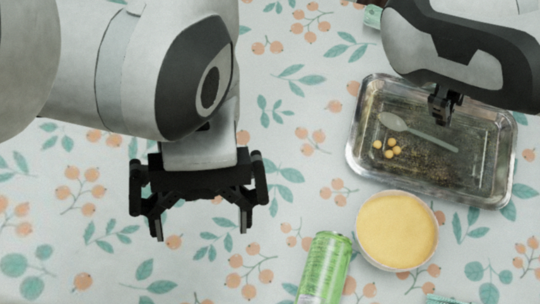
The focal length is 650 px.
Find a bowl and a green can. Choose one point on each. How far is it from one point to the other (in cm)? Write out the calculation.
Bowl: at (400, 241), depth ≈ 89.2 cm
Green can: at (320, 299), depth ≈ 82.1 cm
Difference in the image plane ≈ 13.1 cm
Depth difference = 89.2 - 82.1 = 7.1 cm
Distance = √(difference in the image plane² + depth difference²) = √(13.1² + 7.1²) = 14.9 cm
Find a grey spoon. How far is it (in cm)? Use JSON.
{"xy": [386, 120], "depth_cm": 100.2}
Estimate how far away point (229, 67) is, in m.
0.52
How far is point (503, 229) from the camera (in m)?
0.97
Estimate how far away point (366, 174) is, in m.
0.94
